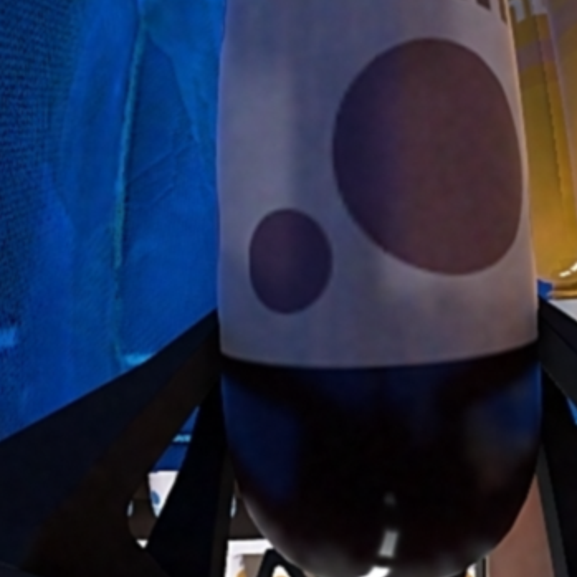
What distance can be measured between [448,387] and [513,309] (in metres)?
0.018

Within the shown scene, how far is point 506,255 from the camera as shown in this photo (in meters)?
0.084

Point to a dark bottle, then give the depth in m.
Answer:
[410, 222], 0.078 m

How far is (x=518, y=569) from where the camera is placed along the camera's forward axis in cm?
58.7

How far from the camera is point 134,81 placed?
29.7cm

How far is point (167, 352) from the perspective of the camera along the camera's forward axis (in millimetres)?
90

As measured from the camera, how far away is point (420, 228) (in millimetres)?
78

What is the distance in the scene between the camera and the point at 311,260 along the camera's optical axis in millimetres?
82

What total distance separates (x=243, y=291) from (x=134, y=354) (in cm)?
23.9

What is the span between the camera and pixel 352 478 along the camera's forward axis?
80 mm

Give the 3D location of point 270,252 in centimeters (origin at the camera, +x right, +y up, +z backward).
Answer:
(-0.3, 0.6, -8.6)

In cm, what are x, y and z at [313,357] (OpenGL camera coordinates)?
(0.4, -1.1, -8.2)

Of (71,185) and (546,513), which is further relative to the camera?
(71,185)

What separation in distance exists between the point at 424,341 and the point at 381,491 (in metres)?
0.025

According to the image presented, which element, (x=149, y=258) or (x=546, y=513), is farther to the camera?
(x=149, y=258)

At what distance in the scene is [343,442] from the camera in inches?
3.18

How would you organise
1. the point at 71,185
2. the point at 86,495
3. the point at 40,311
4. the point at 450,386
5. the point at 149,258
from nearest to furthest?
the point at 86,495 < the point at 450,386 < the point at 40,311 < the point at 71,185 < the point at 149,258
